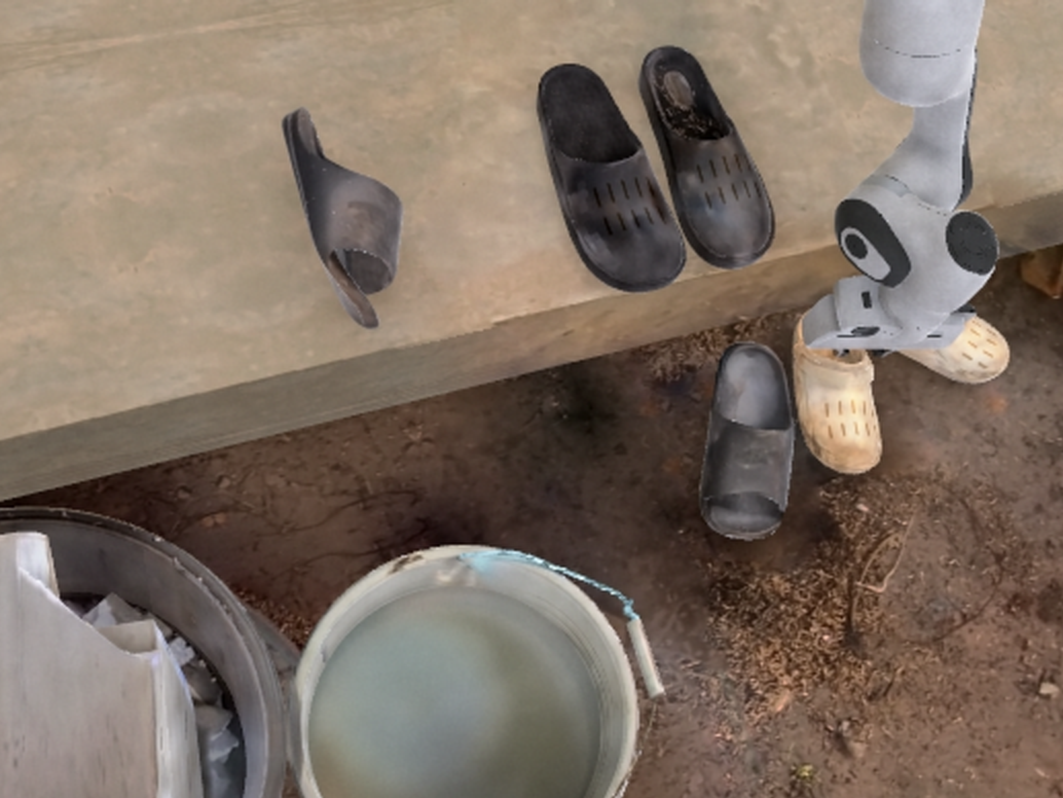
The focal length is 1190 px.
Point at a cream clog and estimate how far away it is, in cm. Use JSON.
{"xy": [831, 428], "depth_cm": 148.5}
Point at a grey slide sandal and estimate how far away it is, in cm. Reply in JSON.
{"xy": [356, 227], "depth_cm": 119.3}
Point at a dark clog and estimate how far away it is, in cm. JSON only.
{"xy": [636, 237], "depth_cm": 133.6}
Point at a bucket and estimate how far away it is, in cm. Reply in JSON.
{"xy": [430, 737], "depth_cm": 115.9}
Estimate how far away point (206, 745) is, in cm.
113.7
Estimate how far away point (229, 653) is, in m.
1.068
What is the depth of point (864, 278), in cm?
139.9
